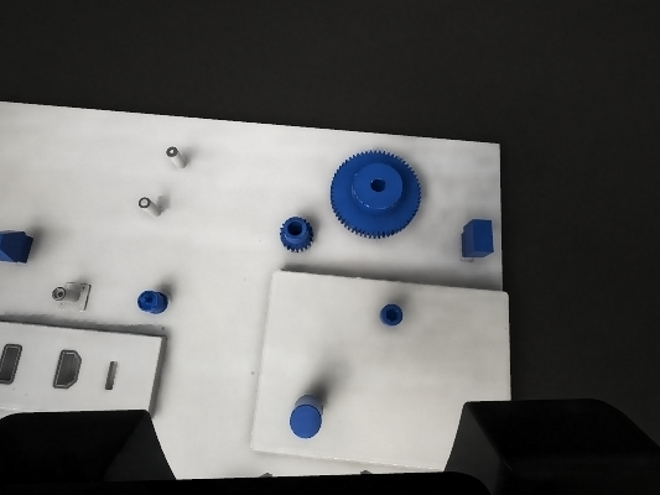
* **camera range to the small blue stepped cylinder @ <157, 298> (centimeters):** 23.7
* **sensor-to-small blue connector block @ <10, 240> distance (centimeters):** 23.9
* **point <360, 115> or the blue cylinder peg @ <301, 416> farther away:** point <360, 115>
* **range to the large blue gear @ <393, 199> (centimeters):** 25.1
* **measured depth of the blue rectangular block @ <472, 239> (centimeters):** 24.2
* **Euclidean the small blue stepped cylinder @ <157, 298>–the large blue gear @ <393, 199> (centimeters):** 16.2
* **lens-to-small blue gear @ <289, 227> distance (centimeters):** 24.8
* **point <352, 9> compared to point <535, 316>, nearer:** point <535, 316>
